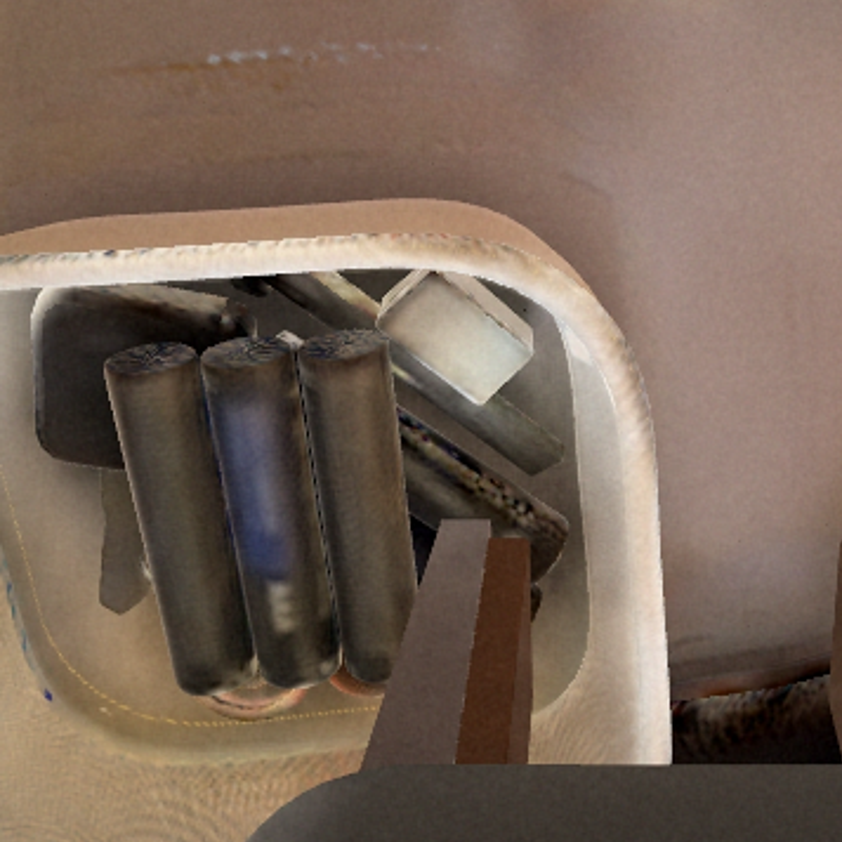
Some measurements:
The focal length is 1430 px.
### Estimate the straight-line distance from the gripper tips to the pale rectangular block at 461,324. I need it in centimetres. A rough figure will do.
Straight-line range from the fingertips to the pale rectangular block at 461,324: 6 centimetres.

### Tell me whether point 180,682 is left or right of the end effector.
To reach point 180,682, the hand has to go left.

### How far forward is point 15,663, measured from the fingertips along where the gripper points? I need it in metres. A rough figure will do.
Along the tool axis, point 15,663 sits beyond the tool tip by 0.05 metres.

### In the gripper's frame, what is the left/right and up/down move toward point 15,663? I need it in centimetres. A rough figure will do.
The in-plane displacement from the gripper axis to point 15,663 amounts to 8 centimetres left and 4 centimetres down.

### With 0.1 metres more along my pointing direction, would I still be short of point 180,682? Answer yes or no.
No.

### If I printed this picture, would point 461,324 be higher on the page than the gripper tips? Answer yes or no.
Yes.

